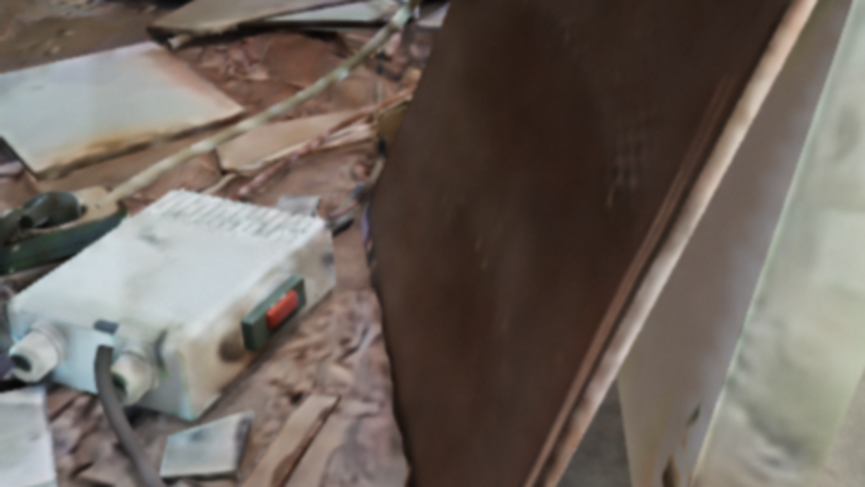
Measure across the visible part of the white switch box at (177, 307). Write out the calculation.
True span: about 18.0 cm
Edges: (64, 384), (315, 215)
Span in pixels = sqrt((315 - 64)^2 + (384 - 215)^2) = 303 px
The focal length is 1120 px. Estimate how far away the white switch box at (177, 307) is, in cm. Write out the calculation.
Depth = focal length * true span / span in pixels = 1120 * 18.0 / 303 = 66.5 cm
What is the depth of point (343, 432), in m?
0.628
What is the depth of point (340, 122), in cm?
98.3
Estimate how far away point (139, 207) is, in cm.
84.9
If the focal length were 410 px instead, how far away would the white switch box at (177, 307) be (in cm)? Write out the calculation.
Depth = focal length * true span / span in pixels = 410 * 18.0 / 303 = 24.4 cm
